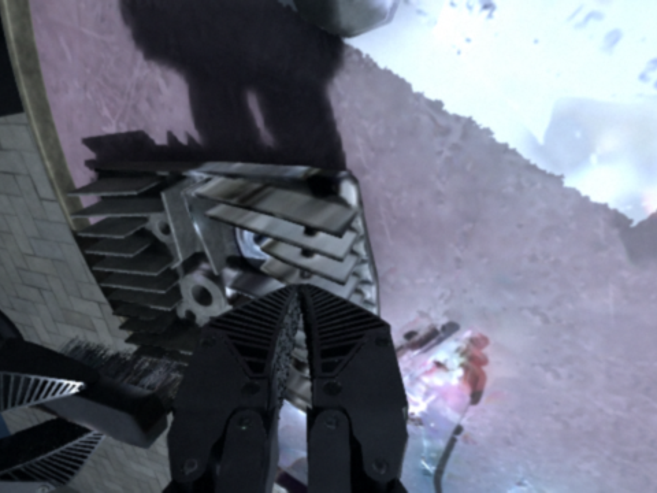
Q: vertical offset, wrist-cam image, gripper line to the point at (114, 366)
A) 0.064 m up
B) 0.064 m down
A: B
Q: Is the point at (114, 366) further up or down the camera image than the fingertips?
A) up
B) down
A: B
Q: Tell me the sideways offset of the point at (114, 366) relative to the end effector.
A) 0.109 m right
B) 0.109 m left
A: B
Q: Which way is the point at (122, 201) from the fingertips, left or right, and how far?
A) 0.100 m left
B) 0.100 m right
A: A
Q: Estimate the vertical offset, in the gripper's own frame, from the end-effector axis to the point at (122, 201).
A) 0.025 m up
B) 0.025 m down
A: A
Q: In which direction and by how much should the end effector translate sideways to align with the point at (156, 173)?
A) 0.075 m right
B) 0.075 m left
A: B
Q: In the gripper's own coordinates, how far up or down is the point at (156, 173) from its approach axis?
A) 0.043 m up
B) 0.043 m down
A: A
